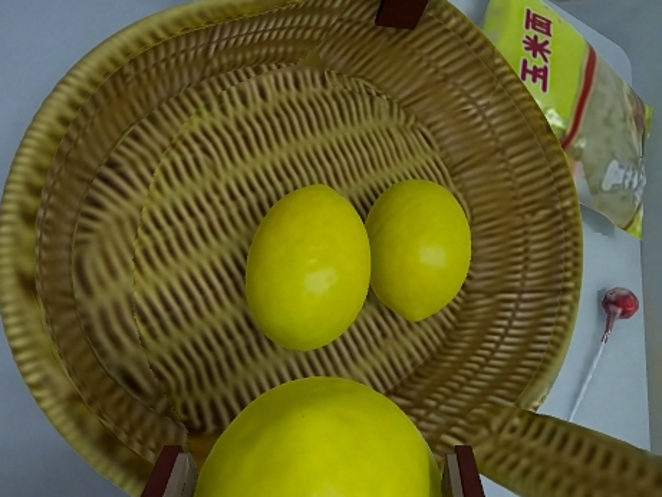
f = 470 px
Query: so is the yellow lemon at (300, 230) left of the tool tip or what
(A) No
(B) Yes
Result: (B)
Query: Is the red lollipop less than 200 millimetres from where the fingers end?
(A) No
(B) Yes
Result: (A)
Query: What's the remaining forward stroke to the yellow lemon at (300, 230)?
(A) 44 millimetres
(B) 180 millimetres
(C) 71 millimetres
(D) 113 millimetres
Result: (D)
